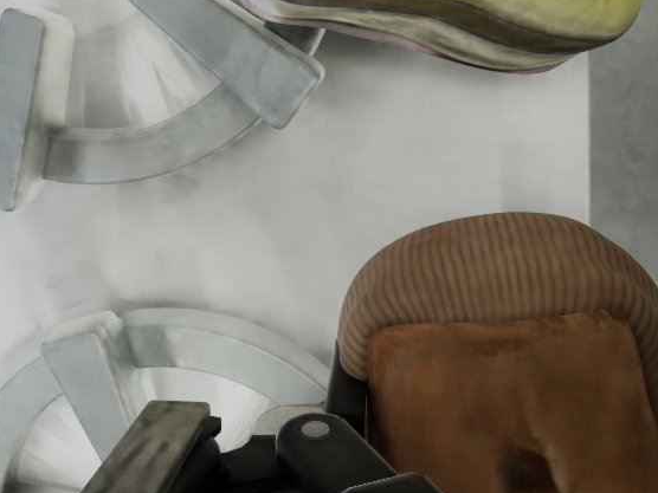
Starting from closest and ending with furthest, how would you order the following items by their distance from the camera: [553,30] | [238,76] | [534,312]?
[534,312]
[553,30]
[238,76]

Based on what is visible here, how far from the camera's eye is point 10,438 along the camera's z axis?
22.6 centimetres

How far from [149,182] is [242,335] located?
4.9cm

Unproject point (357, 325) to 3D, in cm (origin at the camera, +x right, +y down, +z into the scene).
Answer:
(0.5, 1.4, 13.9)

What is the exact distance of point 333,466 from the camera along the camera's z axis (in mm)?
108

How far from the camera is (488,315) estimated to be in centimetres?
12.8

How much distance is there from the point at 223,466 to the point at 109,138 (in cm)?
11.0

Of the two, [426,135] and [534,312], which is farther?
[426,135]

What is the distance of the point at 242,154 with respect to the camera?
0.211 meters

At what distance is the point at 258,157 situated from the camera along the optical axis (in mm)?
211

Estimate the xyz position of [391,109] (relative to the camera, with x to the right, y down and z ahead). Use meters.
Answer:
(0.016, -0.036, 0.205)

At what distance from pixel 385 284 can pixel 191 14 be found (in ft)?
0.266

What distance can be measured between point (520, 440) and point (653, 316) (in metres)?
0.031

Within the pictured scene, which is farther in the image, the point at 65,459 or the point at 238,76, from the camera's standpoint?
the point at 65,459

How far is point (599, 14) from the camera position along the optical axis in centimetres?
15.2

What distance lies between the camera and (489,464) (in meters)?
0.128

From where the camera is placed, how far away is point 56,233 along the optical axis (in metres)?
0.219

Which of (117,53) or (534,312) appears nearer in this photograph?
(534,312)

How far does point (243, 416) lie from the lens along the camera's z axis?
22.9 cm

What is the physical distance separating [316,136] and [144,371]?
3.28 inches

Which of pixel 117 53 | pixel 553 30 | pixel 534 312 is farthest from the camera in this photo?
pixel 117 53

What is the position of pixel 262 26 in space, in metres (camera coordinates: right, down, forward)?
(-0.016, -0.053, 0.187)
